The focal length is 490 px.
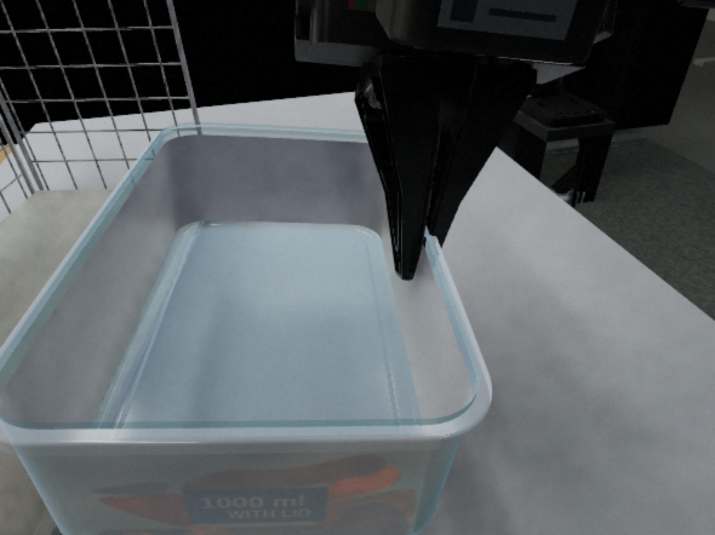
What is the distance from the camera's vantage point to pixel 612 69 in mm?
1420

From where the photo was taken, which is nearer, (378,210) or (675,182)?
(378,210)

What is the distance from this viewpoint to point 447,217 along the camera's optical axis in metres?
0.177

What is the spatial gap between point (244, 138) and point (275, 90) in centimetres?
114.1

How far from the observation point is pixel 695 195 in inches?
67.10

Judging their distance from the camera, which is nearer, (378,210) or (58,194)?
(378,210)

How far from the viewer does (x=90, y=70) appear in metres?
1.206

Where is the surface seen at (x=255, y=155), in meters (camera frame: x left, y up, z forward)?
(0.055, 0.061, 0.263)

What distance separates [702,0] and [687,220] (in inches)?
69.19

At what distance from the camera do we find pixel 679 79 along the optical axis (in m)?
1.575

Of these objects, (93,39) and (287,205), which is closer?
(287,205)

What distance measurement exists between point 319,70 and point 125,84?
495 millimetres

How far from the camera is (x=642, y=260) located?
141.0 cm

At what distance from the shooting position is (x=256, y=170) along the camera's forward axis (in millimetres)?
268

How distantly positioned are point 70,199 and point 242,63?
0.976 metres

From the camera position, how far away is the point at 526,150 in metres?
0.621

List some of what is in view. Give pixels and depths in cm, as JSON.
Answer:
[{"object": "clear plastic food container", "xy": [211, 414], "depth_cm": 17.8}]

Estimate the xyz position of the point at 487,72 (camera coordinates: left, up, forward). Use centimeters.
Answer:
(-4.0, 6.1, 15.2)
